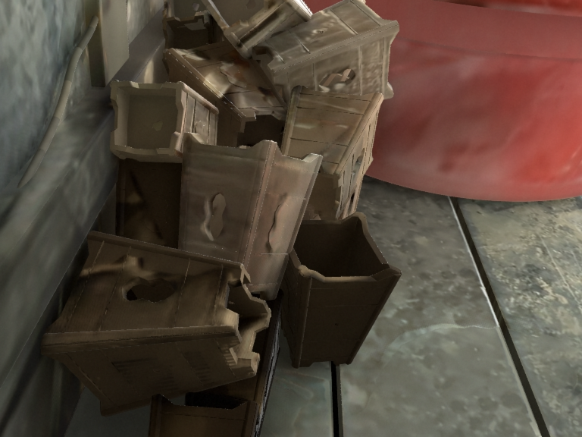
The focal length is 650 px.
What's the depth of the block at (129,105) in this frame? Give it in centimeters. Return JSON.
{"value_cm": 57.1}
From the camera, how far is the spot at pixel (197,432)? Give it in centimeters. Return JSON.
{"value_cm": 45.4}
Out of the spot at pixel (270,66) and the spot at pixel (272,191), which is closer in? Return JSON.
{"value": "spot at pixel (272,191)"}
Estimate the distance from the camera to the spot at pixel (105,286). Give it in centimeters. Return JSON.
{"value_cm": 48.8}
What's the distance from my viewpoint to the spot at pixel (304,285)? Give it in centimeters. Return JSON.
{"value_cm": 54.2}
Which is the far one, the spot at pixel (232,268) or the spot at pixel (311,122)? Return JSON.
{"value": "spot at pixel (311,122)"}
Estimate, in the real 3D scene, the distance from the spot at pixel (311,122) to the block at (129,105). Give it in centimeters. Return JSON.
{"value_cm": 17.1}
